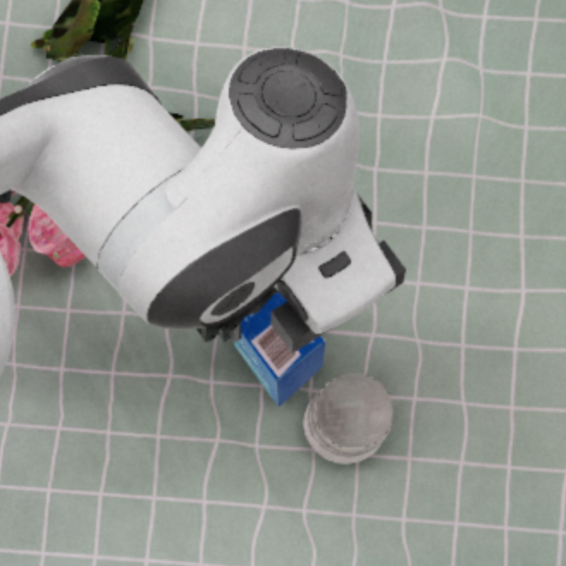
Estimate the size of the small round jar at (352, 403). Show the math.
True size ~ 6.4 cm
Endpoints: (352, 373), (352, 454)
Apparent size = 454 - 373 = 81 px
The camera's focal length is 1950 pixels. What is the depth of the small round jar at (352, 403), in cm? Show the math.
Distance from the camera = focal length * true size / apparent size = 1950 * 6.4 / 81 = 154.1 cm
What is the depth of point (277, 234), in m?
1.150
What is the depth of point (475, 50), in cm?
164.6
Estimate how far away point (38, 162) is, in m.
1.142
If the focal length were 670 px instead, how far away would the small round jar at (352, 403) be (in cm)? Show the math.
Distance from the camera = focal length * true size / apparent size = 670 * 6.4 / 81 = 52.9 cm
